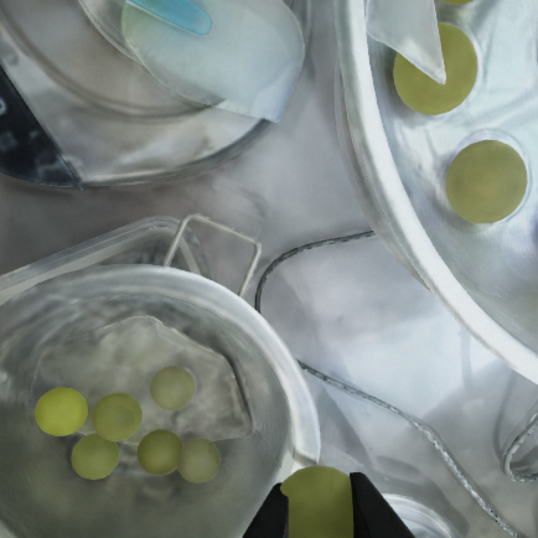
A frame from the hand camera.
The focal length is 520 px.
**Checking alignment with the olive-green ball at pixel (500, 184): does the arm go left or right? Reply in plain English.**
To center on the olive-green ball at pixel (500, 184), the arm must translate right.

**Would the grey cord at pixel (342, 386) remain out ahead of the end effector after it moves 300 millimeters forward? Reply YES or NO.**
NO.

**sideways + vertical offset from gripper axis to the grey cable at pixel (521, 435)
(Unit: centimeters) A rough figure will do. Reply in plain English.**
The sideways and vertical offset from the gripper's axis to the grey cable at pixel (521, 435) is 14 centimeters to the right and 13 centimeters down.

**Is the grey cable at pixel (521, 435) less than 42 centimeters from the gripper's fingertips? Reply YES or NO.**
YES.

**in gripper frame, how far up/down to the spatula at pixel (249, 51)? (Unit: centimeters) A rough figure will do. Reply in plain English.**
The up/down offset of the spatula at pixel (249, 51) from the tool axis, in the tool frame, is 9 centimeters up.

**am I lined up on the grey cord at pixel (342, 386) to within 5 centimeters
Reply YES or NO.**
NO.

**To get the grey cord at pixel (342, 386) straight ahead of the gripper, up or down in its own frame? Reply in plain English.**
In the gripper's own frame, the vertical direction toward the grey cord at pixel (342, 386) is down.

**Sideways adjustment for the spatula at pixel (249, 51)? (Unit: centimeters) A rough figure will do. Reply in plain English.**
Laterally, the spatula at pixel (249, 51) lies away from the gripper tips by 3 centimeters to the left.

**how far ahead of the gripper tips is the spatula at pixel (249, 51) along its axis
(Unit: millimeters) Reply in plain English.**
Projected onto the approach axis, the distance from the fingertips to the spatula at pixel (249, 51) comes to 191 millimeters.

